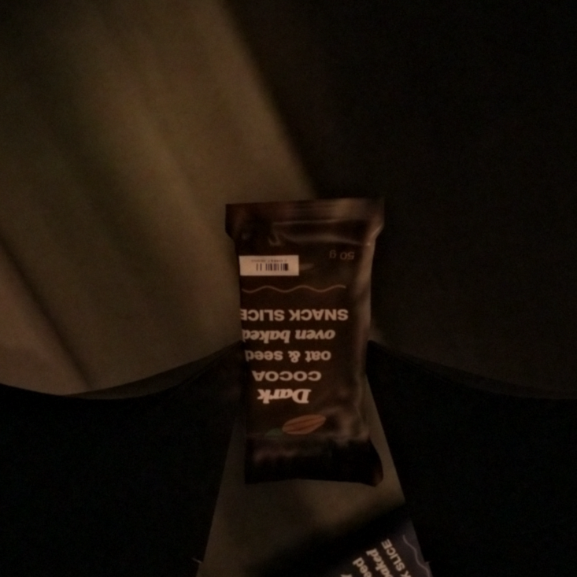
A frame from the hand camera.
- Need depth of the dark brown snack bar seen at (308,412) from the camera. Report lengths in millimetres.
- Roughly 123 mm.
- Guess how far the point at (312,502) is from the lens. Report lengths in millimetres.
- Roughly 164 mm.
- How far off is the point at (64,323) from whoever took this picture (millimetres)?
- Roughly 147 mm.
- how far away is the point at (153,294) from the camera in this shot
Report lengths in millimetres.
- Roughly 147 mm.
